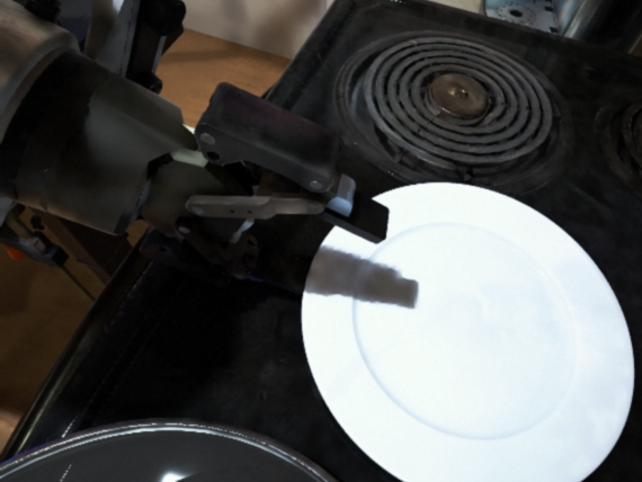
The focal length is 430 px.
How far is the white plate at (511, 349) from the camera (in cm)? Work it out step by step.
True size ≈ 22.1 cm
Edge pixels: (303, 335), (629, 335)
Apparent size = 629 - 303 = 326 px
Depth = focal length · true size / apparent size = 430 · 22.1 / 326 = 29.2 cm
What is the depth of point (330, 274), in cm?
30.3
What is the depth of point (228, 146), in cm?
17.7
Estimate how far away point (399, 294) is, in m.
0.310
